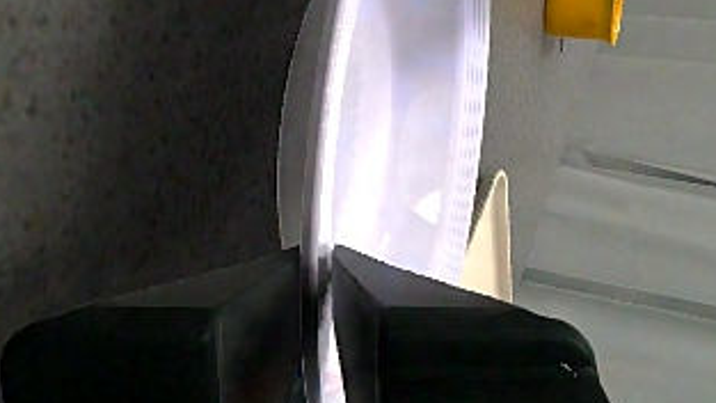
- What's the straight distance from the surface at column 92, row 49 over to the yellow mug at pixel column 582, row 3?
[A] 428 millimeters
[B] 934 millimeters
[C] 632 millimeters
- [C] 632 millimeters
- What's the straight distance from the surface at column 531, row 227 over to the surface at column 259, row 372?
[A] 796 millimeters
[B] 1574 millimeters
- [A] 796 millimeters
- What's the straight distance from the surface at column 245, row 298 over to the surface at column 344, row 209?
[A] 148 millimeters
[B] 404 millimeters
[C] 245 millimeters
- [A] 148 millimeters
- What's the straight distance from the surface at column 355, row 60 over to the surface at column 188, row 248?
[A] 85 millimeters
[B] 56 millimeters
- [A] 85 millimeters
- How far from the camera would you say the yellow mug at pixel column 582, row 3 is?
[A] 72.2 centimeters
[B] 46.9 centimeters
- [A] 72.2 centimeters
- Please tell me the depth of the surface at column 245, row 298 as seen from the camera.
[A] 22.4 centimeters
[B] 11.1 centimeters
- [B] 11.1 centimeters
